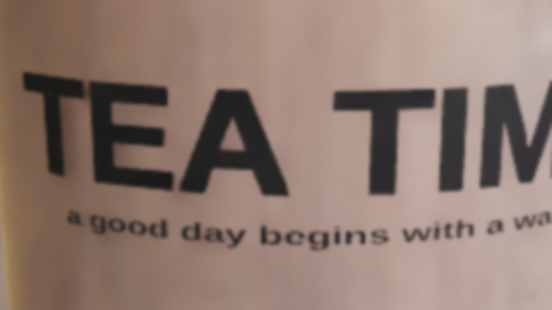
**Guess how far the spot at (102, 145) is from the lens. Tell me briefly.**
It's 122mm away.

**Could you work out the distance between the spot at (26, 266) and the spot at (434, 136)? Tell me briefly.**
51mm

**the depth at the spot at (24, 43)? Tell me briefly.**
That's 128mm.

